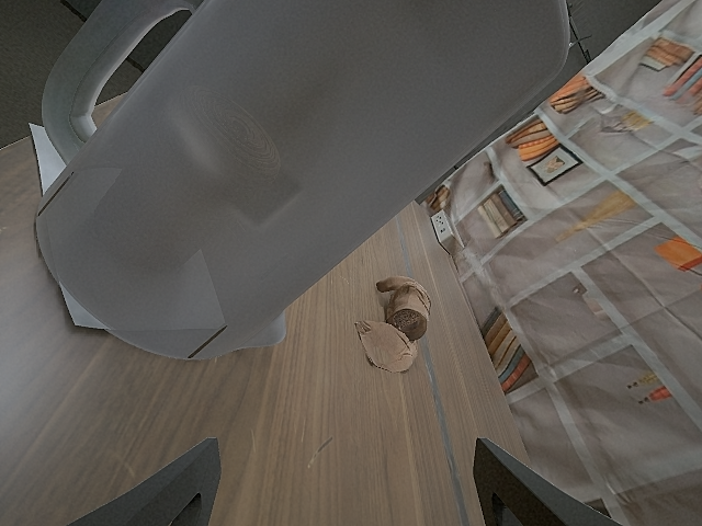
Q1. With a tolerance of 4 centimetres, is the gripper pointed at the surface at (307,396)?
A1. no

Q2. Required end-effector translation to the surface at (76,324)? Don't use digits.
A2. fourteen centimetres left / zero centimetres up / eight centimetres forward

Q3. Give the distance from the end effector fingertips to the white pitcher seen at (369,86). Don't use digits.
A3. thirteen centimetres

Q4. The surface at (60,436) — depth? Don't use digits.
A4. seventeen centimetres

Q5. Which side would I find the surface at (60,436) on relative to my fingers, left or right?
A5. left

